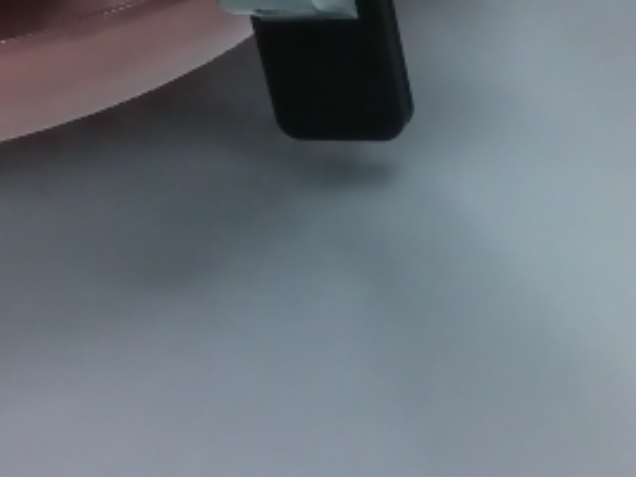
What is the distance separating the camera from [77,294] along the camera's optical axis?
0.21 metres

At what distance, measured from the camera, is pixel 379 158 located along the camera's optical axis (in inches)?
9.04

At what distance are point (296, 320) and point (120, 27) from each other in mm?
56

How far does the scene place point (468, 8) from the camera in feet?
0.89

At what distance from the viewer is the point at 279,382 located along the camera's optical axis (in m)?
0.19

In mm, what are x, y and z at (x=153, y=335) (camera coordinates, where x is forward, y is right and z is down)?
(198, -23, 13)

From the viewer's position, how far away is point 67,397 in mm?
189

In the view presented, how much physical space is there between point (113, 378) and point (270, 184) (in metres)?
0.05

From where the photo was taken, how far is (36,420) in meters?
0.19

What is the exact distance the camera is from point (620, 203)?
0.21 meters

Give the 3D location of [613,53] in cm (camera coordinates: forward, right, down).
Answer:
(24.9, 5.2, -3.3)

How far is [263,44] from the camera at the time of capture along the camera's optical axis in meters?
0.22

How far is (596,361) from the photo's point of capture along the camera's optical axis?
0.18 meters

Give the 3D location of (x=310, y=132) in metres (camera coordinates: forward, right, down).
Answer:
(0.224, -0.001, -0.017)

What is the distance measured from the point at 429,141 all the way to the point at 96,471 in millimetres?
85
